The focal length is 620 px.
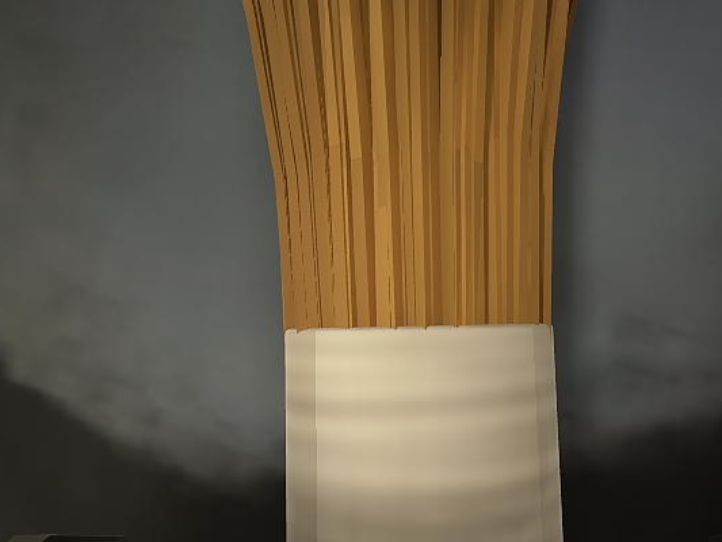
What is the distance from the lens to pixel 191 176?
0.474 ft

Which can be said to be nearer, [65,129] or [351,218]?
[351,218]

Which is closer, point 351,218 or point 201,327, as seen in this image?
point 351,218

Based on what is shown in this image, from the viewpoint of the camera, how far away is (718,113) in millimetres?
133

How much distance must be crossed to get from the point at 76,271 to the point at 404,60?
95mm

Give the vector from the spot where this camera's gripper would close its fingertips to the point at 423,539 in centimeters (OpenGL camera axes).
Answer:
(0.2, 0.3, -0.5)

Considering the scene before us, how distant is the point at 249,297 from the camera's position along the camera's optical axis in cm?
14.3

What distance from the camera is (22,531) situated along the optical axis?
0.484ft

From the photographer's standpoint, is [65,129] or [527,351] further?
[65,129]

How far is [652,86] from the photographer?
134 mm

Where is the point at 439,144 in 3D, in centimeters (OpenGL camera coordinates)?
(1.2, 2.0, -9.7)

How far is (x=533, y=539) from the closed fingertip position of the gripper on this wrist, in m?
0.022

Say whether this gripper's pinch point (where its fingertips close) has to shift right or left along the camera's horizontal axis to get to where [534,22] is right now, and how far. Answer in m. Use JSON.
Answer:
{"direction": "right", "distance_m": 0.021}

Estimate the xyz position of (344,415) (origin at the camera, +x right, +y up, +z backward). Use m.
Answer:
(-0.002, -0.022, -0.097)

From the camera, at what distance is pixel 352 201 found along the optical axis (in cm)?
9.9

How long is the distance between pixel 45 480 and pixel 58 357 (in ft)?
0.095

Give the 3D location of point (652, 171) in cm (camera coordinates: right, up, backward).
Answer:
(6.3, 2.2, -13.4)

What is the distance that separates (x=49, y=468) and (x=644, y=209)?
0.147 m

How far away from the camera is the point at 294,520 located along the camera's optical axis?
10.5 centimetres

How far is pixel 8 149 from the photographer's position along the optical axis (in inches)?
5.88

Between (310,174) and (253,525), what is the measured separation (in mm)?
85

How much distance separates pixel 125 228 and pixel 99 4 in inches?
2.08

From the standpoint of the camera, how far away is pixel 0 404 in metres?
0.149

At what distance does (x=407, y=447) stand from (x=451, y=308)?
2.2 centimetres
